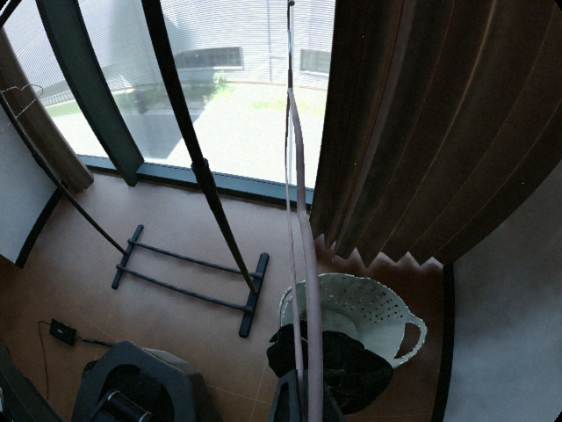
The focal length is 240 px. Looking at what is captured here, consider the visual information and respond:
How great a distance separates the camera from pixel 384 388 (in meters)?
0.480

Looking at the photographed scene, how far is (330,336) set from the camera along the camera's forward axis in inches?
25.44

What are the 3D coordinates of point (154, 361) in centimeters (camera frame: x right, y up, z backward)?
(-38.1, -45.5, -54.7)

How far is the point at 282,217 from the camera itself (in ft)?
3.816

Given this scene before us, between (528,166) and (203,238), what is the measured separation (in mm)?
1348

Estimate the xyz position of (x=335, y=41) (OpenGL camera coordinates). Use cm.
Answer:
(9.5, 29.9, -33.9)

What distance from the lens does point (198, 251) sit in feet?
3.488

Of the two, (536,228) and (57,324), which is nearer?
(536,228)

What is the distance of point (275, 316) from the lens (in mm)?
898

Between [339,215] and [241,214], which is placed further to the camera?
[241,214]

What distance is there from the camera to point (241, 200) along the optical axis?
4.009ft

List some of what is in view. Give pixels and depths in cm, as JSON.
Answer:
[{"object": "charger", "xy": [66, 336], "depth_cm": 73.2}, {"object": "clothes rack", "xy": [203, 169], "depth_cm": 33.4}, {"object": "white laundry basket", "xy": [339, 316], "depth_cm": 88.6}, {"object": "wire hanger", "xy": [313, 349], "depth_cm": 5.1}]

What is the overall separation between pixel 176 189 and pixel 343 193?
3.223 ft

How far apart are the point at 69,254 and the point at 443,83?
1829 mm

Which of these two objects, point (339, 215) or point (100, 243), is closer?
point (339, 215)

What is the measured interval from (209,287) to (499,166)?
3.806 ft

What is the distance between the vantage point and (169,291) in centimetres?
94.8

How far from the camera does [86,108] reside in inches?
31.29
